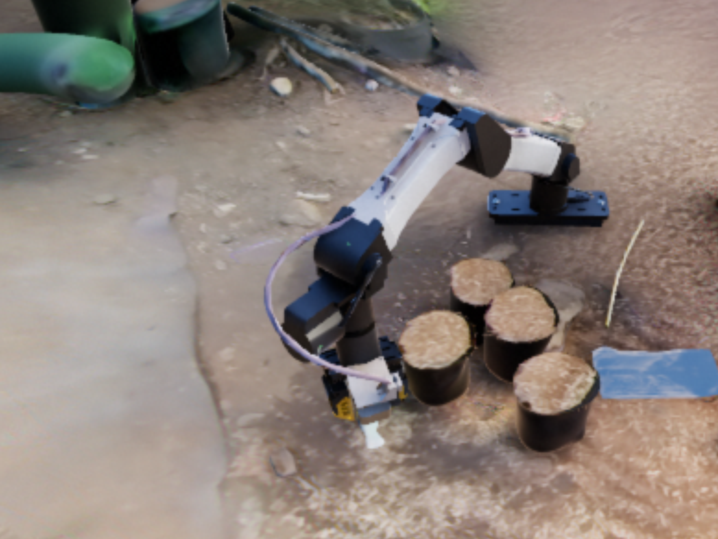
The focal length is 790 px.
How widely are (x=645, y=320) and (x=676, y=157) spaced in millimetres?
435

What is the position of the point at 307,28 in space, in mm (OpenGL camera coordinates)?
(-113, 521, -1757)

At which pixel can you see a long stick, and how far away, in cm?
(239, 10), 188.5 cm

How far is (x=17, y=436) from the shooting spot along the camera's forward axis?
42.52 inches

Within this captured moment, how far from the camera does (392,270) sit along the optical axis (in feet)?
4.336

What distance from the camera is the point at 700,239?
1.316 m

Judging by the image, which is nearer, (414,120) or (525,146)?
(525,146)

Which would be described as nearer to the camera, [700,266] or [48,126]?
[700,266]

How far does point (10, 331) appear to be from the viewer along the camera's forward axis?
122.2cm

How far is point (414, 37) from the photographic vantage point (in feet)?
5.781

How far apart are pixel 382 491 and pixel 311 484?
0.094 m

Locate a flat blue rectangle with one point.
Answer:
[626, 384]

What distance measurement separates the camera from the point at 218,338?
3.931 ft

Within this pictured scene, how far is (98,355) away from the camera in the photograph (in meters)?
1.173

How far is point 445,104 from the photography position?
1.042m

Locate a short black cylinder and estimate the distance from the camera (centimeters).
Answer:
(563, 388), 97.0 centimeters

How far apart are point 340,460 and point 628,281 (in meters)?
0.549

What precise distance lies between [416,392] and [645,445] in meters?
0.305

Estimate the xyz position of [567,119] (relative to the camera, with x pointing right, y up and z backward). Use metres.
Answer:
(0.414, 0.296, -1.596)

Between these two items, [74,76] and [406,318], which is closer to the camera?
[406,318]
